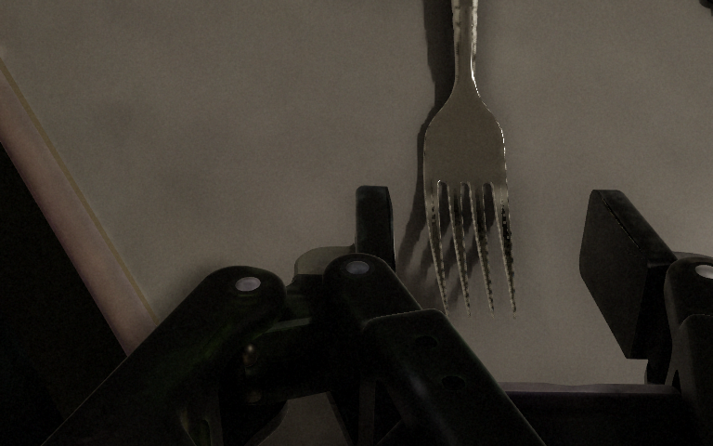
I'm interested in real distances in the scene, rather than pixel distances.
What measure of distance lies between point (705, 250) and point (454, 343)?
0.483 feet

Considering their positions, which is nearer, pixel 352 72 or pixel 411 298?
pixel 411 298

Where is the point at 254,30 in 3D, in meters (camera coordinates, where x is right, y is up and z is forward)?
(-0.032, 0.061, 0.232)

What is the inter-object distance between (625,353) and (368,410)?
6.4 cm

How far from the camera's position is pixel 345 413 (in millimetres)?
126

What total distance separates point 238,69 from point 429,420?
16.6cm

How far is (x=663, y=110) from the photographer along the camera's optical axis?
0.227 metres

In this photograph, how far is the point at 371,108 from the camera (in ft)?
0.740

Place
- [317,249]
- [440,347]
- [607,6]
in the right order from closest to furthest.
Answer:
[440,347]
[317,249]
[607,6]

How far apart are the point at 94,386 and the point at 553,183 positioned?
0.848m

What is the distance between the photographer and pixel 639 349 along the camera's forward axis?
142 mm

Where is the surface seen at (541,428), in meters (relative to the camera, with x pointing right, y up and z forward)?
(0.023, -0.026, 0.093)

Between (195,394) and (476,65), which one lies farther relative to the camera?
(476,65)

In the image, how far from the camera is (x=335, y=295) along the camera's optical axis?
0.393 feet

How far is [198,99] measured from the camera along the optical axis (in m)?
0.225

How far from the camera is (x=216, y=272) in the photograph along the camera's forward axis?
0.404 feet

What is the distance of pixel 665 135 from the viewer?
225 millimetres
